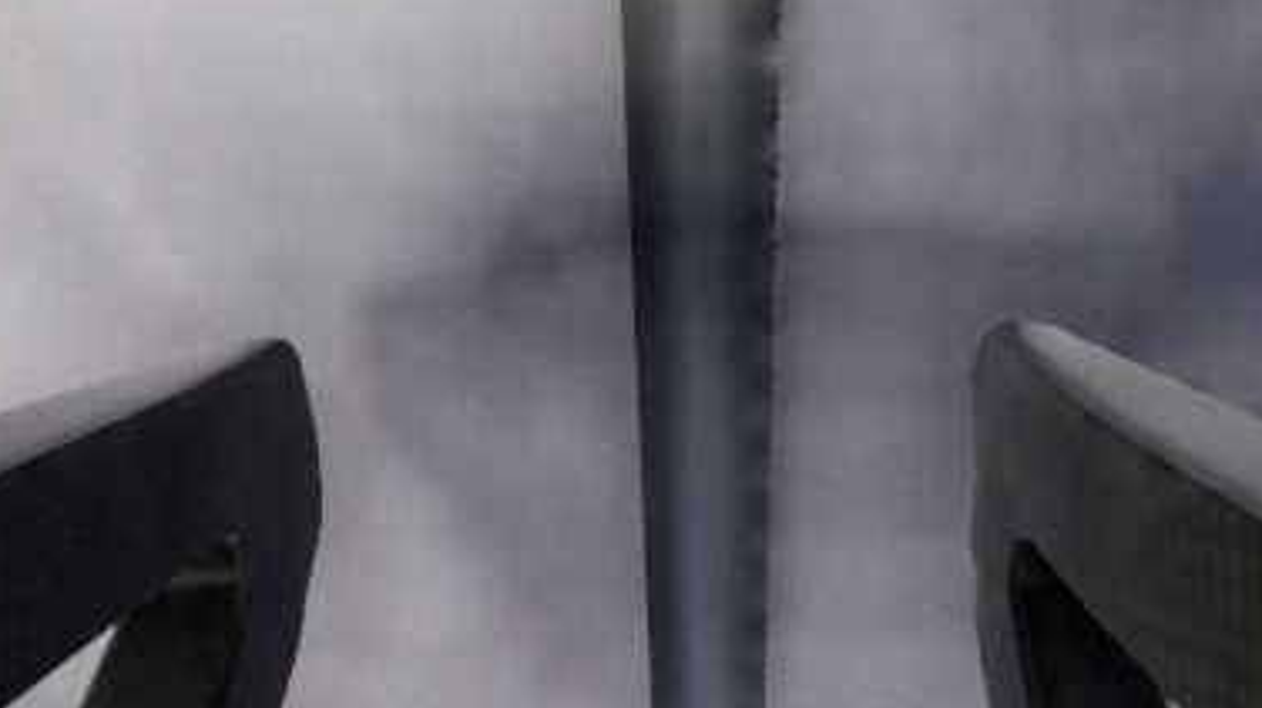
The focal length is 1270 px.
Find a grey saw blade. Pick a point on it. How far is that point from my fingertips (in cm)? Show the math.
Where the fingertips would meet: pixel (641, 407), depth ~ 8.6 cm
Grey saw blade: pixel (706, 273), depth ~ 9.1 cm
Forward = object depth - fingertip depth = 9.1 - 8.6 = 0.5 cm
Right of the fingertips ~ 0.4 cm
Down from the fingertips ~ -0.9 cm
Total distance = sqrt(forward**2 + right**2 + down**2) = sqrt(0.5**2 + 0.4**2 + (-0.9)**2) = 1.1 cm
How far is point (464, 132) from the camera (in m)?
0.09
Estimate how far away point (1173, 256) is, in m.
0.09
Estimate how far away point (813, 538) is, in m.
0.11
